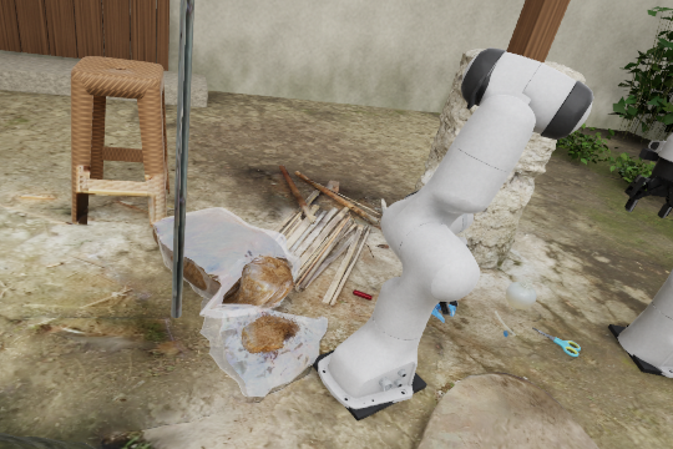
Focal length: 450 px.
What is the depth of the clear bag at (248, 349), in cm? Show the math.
Physical size ≈ 23.8 cm
Edges: (210, 344), (315, 360)
Size in pixels = sqrt((315 - 210)^2 + (360 - 344)^2) = 106 px
Depth = focal length * physical size / size in pixels = 450 * 23.8 / 106 = 101.0 cm
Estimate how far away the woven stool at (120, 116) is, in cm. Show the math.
Physical size ≈ 41.1 cm
Edges: (120, 58), (120, 195)
Size in pixels = 195 - 58 = 137 px
Depth = focal length * physical size / size in pixels = 450 * 41.1 / 137 = 135.0 cm
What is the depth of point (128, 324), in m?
1.04
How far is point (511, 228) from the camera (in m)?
1.44
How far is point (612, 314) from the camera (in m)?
1.37
